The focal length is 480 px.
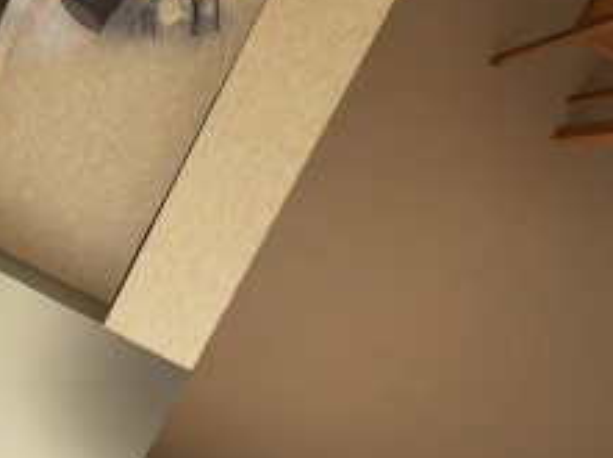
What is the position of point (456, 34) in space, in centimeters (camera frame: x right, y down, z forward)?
(55.9, -81.5, 231.4)

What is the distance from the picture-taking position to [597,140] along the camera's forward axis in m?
2.290

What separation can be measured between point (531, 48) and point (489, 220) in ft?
2.332

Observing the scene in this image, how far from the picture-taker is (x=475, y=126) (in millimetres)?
2385

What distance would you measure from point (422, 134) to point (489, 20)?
521 millimetres

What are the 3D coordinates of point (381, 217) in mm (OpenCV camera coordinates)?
(275, -51, 2338)

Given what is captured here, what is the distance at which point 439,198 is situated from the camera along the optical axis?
238.9 centimetres

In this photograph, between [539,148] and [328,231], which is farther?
[539,148]

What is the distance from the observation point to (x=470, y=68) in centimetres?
234.7

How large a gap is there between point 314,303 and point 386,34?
1.199 m

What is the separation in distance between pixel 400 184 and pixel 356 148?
250mm

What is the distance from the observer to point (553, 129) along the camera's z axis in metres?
2.467

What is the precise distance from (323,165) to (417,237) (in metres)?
0.524

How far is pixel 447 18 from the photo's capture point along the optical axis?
2.297 metres

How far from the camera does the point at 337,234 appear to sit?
2299 millimetres

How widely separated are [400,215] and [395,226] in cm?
5.3

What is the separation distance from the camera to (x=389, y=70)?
7.428 ft

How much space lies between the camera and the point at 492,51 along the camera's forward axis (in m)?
2.360

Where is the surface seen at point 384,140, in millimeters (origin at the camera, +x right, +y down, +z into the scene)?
(282, -386, 2297)
